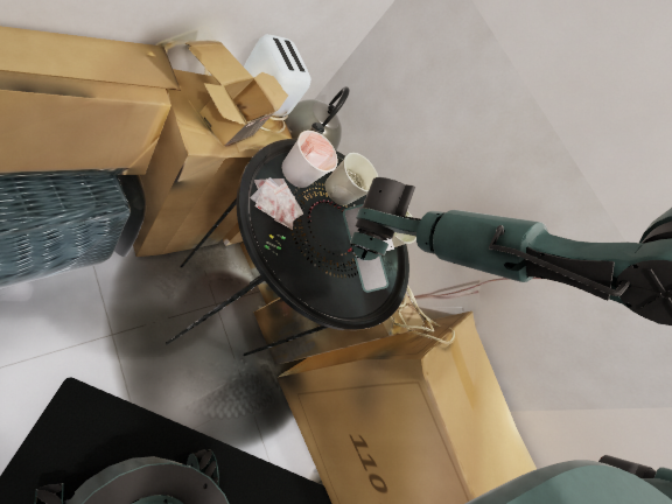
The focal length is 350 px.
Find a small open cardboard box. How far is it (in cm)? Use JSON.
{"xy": [235, 99], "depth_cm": 96.0}
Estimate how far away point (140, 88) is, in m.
0.785
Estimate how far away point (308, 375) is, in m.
1.297
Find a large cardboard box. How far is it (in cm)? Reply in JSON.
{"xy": [70, 103], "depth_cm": 70.6}
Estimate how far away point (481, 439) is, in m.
0.959
